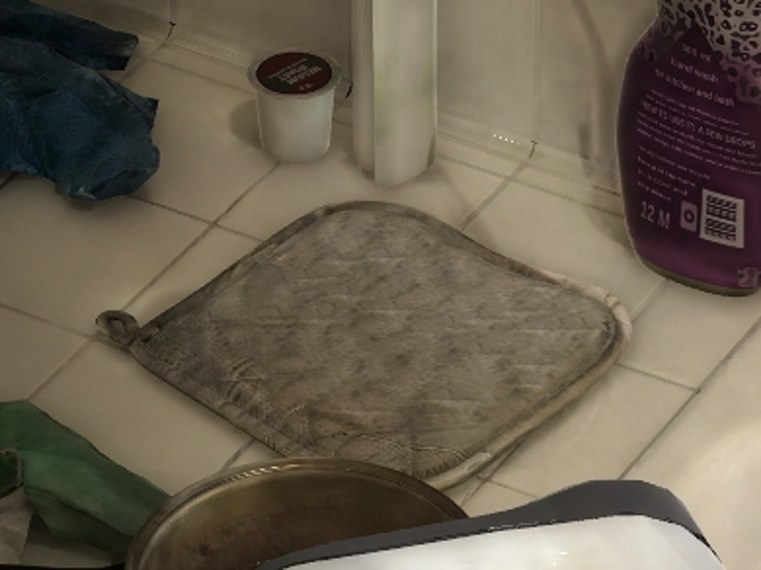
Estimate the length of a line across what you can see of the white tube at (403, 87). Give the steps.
Physical size ≈ 4.3 cm
Opposite edges: (353, 87), (437, 87)
Size in the image = 437 − 353 = 84 px
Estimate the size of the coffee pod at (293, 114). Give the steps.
Physical size ≈ 6.1 cm
Opposite edges: (293, 47), (293, 163)
Size in the image = 163 − 47 = 116 px
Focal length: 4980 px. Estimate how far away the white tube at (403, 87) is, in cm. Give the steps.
Distance = focal length × physical size ÷ size in the image = 4980 × 4.3 ÷ 84 = 254.9 cm
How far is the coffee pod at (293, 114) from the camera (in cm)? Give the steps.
Distance = focal length × physical size ÷ size in the image = 4980 × 6.1 ÷ 116 = 261.9 cm
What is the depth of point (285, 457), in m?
2.388
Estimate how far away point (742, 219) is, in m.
2.466
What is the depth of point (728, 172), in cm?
245.3
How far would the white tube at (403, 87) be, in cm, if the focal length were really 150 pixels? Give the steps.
Distance = focal length × physical size ÷ size in the image = 150 × 4.3 ÷ 84 = 7.7 cm
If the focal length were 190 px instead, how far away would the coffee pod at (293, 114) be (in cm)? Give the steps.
Distance = focal length × physical size ÷ size in the image = 190 × 6.1 ÷ 116 = 10.0 cm
